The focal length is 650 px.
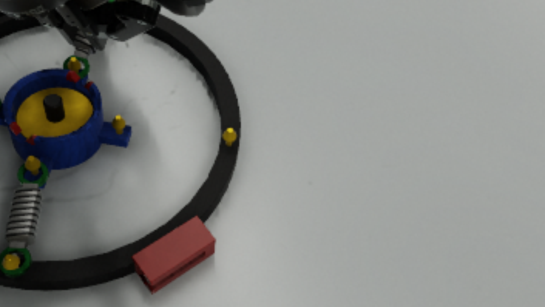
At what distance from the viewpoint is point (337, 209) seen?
1.423 ft

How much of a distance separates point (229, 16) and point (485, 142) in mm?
222

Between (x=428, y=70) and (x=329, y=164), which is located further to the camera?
(x=428, y=70)

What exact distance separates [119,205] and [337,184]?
0.479 feet

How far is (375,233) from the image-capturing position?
427mm

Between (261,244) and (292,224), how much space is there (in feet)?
0.083

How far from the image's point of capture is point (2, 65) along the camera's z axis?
0.468 meters

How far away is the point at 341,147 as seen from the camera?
46.2 cm

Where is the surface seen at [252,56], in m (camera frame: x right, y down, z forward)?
(-0.015, -0.075, 0.499)

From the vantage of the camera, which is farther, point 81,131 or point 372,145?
point 372,145

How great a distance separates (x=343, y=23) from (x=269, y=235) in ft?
0.667

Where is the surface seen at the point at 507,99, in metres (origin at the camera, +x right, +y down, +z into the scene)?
(0.183, -0.042, 0.504)

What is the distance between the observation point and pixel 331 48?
0.512 m

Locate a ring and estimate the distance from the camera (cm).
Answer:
(159, 247), 38.3 cm

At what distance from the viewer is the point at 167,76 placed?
479 mm

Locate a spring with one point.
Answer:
(23, 222)

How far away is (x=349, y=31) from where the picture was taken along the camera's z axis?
0.525 m

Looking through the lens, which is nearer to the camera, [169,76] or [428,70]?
[169,76]

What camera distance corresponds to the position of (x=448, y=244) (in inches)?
16.87

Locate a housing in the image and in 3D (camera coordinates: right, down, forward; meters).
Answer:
(53, 77), at (-0.146, -0.051, 0.431)
